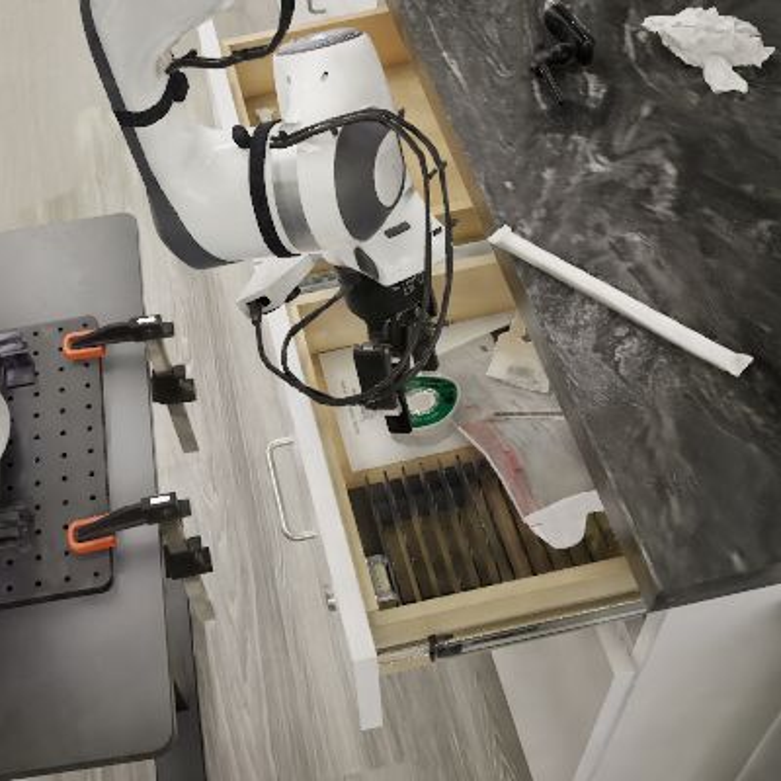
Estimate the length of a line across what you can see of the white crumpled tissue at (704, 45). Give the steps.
Real span: about 6.0 cm
Opposite edges: (688, 64), (731, 17)
Apparent span = sqrt((731 - 688)^2 + (64 - 17)^2) = 64 px
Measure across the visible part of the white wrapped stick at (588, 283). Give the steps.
Real span: about 23.7 cm
Opposite edges: (494, 232), (745, 368)
Apparent span = sqrt((745 - 494)^2 + (368 - 232)^2) = 285 px
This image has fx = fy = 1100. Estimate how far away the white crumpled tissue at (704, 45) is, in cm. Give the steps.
Depth = focal length * real span / apparent span = 1100 * 6.0 / 64 = 103.1 cm
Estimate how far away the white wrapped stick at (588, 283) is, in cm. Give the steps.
Depth = focal length * real span / apparent span = 1100 * 23.7 / 285 = 91.5 cm
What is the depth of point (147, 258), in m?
2.20
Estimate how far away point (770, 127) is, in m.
1.01
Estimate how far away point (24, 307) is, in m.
1.14
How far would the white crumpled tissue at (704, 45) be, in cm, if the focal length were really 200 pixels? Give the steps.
Depth = focal length * real span / apparent span = 200 * 6.0 / 64 = 18.8 cm
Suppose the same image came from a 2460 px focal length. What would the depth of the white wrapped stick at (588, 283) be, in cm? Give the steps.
Depth = focal length * real span / apparent span = 2460 * 23.7 / 285 = 204.6 cm
